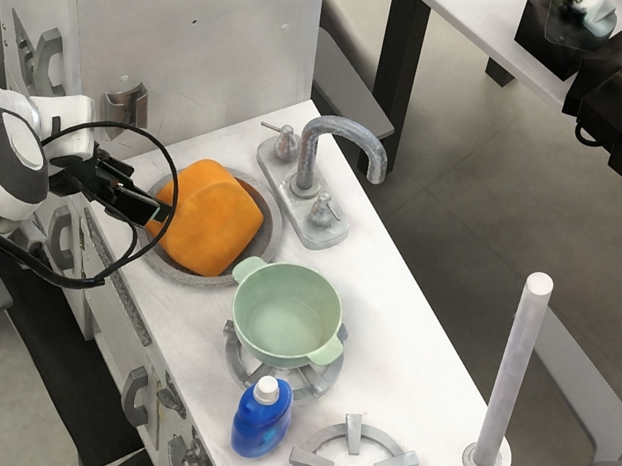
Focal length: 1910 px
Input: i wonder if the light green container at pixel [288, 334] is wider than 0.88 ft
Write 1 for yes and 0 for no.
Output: 0
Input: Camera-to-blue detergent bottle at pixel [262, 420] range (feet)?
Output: Around 6 ft.
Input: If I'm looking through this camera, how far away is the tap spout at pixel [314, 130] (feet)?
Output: Around 7 ft.
